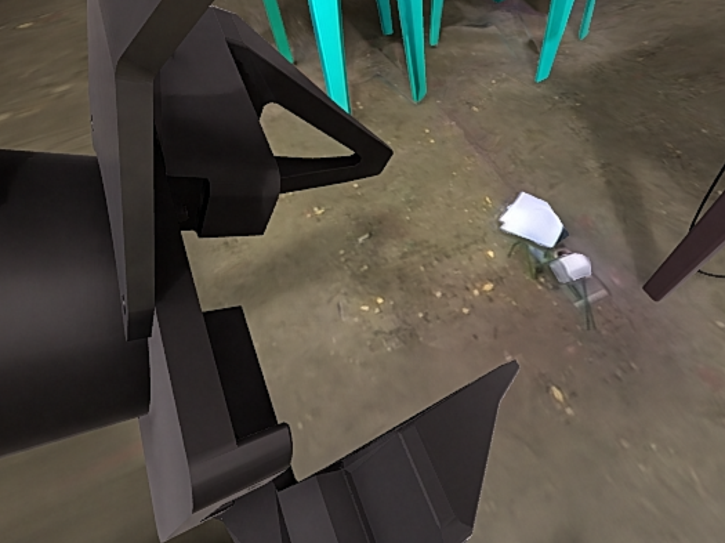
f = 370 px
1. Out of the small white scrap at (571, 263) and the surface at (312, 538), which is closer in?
The surface at (312, 538) is the nearer one.
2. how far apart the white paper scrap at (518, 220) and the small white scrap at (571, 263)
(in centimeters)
Roughly 14.1 centimetres.
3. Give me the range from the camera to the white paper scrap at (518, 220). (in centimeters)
I'd say 75.0 centimetres.
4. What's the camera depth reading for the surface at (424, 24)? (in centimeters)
Roughly 132.4 centimetres from the viewpoint.
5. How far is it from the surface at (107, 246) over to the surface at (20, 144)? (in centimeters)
It comes to 160.3 centimetres.
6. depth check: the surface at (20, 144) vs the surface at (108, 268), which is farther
The surface at (20, 144) is deeper.
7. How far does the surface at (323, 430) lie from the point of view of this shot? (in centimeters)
About 63.7 centimetres from the camera.
